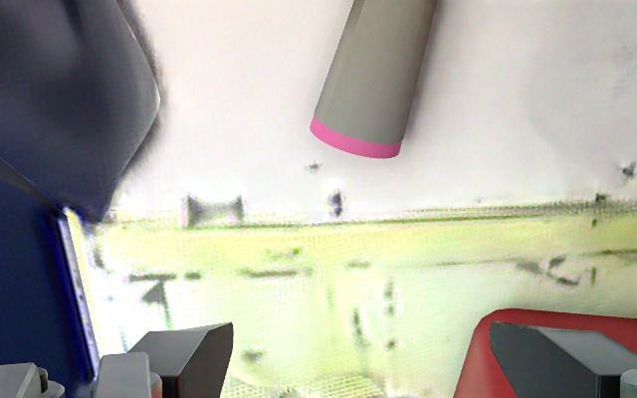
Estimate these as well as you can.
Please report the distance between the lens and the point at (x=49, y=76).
340 mm
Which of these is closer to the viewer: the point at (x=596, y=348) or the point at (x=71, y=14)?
the point at (x=596, y=348)
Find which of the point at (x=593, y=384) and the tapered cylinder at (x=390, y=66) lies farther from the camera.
the tapered cylinder at (x=390, y=66)
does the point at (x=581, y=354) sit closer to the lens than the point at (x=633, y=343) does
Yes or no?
yes
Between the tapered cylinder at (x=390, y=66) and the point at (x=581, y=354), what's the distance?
230 mm
